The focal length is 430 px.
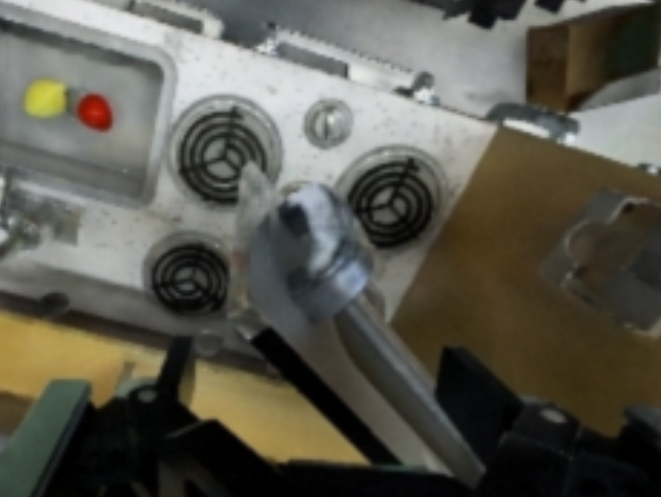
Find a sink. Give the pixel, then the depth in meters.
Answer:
(15, 41), 0.453 meters

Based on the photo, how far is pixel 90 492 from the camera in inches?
3.57

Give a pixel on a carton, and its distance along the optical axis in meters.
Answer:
[616,58], 0.997 meters

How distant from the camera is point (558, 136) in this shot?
20.97 inches

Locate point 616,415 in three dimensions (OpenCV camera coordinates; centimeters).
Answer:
(16.3, 11.0, 32.6)

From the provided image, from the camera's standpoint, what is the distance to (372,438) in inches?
5.86

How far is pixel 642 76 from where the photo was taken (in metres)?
1.015

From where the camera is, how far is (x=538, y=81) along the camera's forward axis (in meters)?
1.077

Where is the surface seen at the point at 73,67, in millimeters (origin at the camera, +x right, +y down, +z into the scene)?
(-332, -221, 479)

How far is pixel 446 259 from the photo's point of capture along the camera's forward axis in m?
0.559

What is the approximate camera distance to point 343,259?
0.162m

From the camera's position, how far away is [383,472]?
0.091m
